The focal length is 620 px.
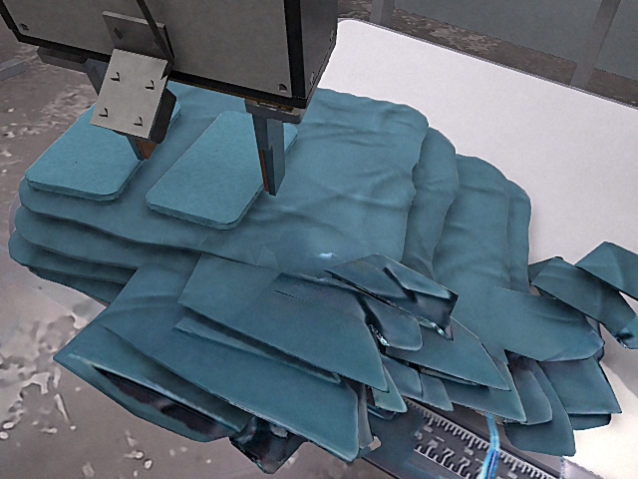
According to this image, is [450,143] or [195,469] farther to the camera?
[195,469]

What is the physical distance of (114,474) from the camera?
109.7 cm

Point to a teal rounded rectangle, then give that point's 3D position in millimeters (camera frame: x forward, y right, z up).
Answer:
[228, 172], at (388, -56, 42)

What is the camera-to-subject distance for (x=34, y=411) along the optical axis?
117.6 centimetres

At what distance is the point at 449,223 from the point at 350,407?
192mm

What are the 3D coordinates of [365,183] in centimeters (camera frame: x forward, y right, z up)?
(40.9, 3.0, 3.7)

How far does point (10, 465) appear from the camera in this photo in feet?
3.581

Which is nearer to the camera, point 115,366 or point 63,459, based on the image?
point 115,366

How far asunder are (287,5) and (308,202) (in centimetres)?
17.9

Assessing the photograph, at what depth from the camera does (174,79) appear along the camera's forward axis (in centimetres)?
27.9

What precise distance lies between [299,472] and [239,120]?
0.861m

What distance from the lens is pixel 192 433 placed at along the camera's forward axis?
31.5cm

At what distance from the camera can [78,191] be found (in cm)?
36.4

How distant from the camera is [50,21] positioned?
266 millimetres

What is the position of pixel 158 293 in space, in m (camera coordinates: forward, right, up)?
(0.348, -0.090, -0.030)

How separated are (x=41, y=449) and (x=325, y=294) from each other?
997 millimetres

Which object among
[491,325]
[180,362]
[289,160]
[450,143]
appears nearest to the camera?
[180,362]

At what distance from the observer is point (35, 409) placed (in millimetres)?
1179
